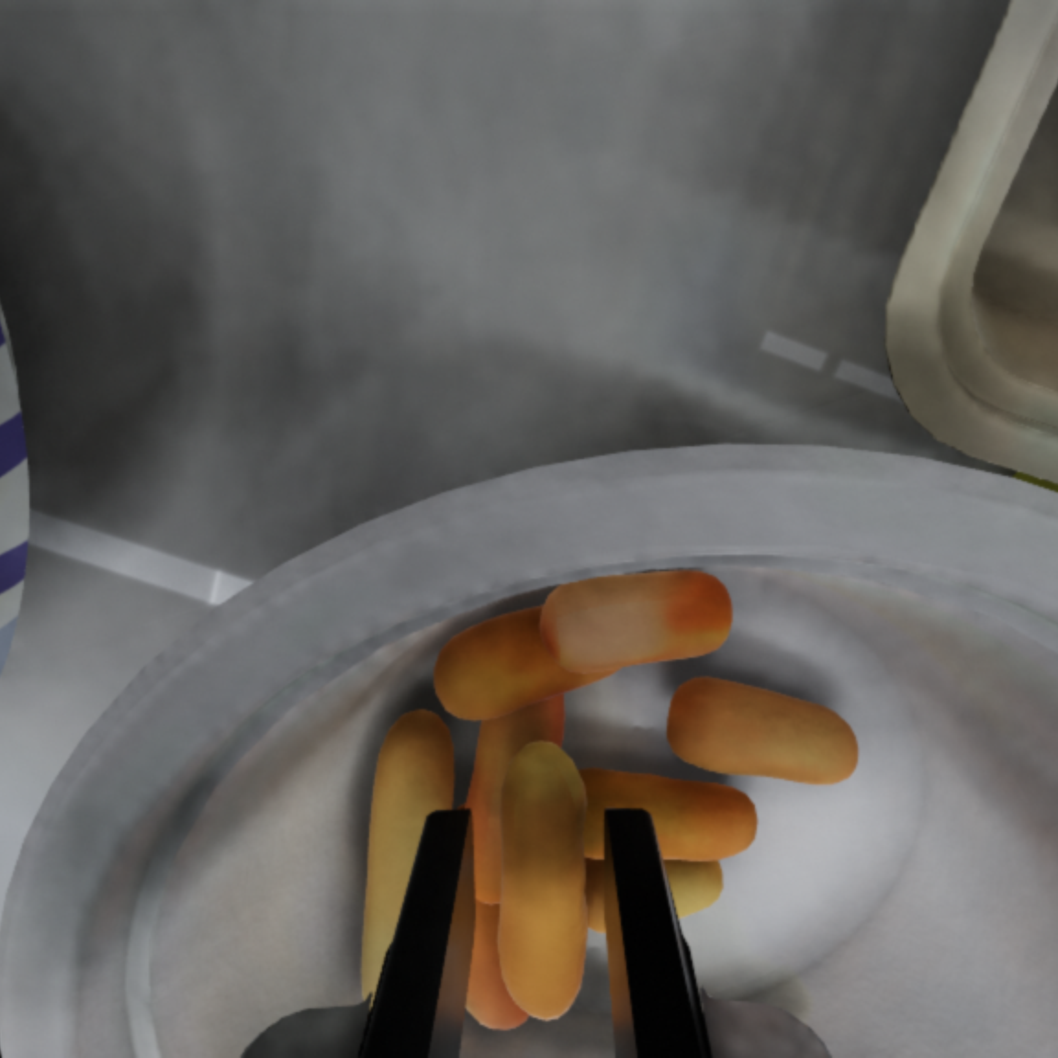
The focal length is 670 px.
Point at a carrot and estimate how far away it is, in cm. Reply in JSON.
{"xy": [555, 888], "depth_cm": 10.0}
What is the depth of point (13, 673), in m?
0.125
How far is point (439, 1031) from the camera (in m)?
0.068
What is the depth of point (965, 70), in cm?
9.3
